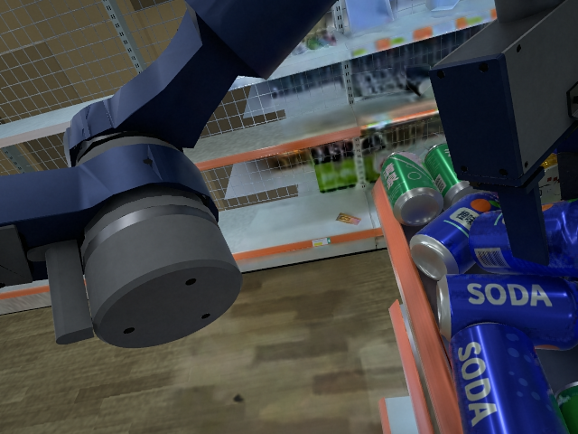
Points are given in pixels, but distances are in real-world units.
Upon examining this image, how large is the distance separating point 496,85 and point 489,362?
0.199m

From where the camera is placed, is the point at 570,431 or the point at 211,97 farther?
the point at 570,431

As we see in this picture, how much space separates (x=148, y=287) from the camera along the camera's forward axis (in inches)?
5.04

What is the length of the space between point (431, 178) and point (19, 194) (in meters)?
0.444

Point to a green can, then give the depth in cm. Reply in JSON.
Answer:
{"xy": [409, 172], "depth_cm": 47.0}

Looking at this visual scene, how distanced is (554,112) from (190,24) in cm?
22.5

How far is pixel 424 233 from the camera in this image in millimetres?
385

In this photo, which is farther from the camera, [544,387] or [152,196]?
[544,387]

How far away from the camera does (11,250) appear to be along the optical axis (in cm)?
14.0

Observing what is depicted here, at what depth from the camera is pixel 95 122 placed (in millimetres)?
182

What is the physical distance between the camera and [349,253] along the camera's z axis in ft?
5.742

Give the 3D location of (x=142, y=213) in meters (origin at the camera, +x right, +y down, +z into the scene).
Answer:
(-0.060, -0.001, 0.142)

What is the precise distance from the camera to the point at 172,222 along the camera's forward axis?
0.142m

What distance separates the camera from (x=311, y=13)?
16.5cm

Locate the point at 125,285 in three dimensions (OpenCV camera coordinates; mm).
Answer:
(-58, 24, 124)

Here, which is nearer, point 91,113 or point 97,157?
point 97,157

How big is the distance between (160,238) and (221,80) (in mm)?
97

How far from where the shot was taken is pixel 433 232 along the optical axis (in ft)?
1.247
